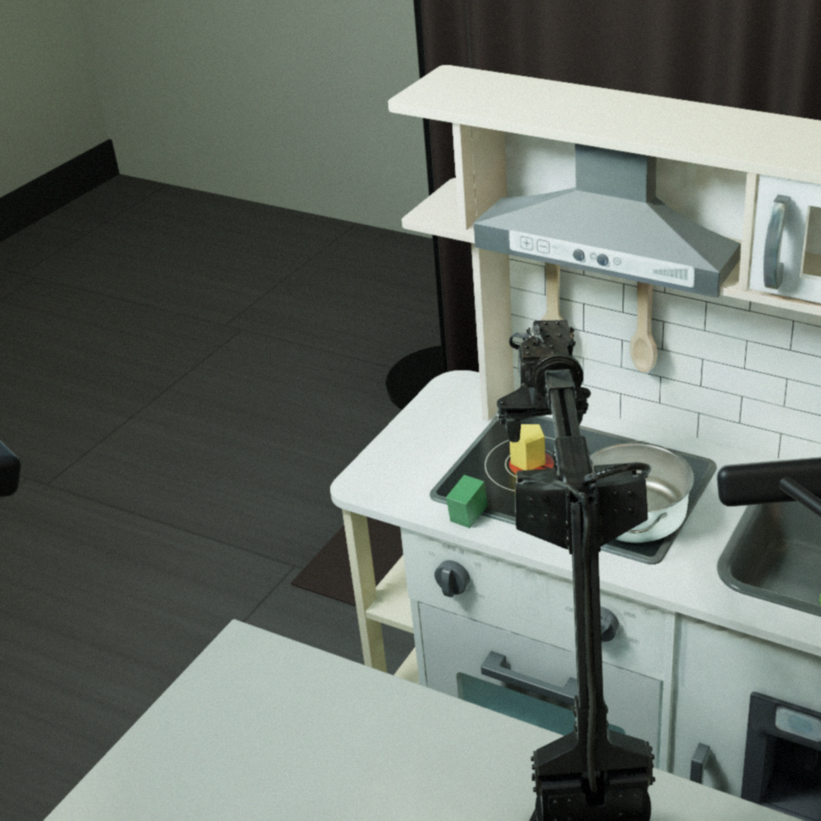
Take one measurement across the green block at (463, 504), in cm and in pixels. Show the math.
Actual span ≈ 5.7 cm
Opposite edges: (451, 521), (482, 480)
Apparent span = √((482 - 451)² + (521 - 480)²) = 51 px
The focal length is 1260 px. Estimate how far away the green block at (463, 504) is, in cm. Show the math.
Depth = focal length · actual span / apparent span = 1260 · 5.7 / 51 = 140.8 cm
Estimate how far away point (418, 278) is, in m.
2.957
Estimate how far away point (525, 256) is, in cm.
131.8
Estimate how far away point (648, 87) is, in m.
2.062
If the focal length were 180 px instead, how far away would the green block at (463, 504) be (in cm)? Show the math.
Depth = focal length · actual span / apparent span = 180 · 5.7 / 51 = 20.1 cm
